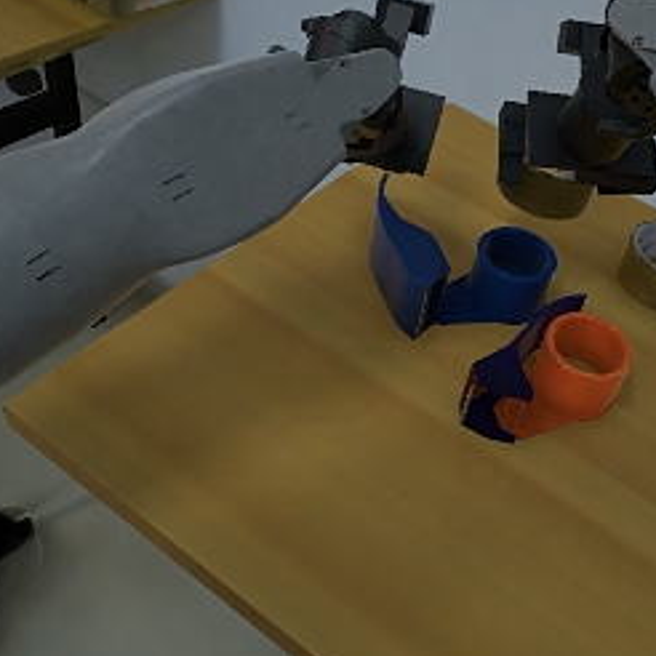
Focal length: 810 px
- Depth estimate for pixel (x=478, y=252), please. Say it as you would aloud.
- seventy centimetres
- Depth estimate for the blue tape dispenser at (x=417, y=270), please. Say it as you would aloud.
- sixty-six centimetres
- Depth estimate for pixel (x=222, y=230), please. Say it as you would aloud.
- forty-five centimetres
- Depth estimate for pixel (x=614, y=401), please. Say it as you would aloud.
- sixty-six centimetres
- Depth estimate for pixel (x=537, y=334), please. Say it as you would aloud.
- sixty-eight centimetres
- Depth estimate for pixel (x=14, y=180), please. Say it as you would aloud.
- forty-one centimetres
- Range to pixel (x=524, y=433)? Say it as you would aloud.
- sixty-three centimetres
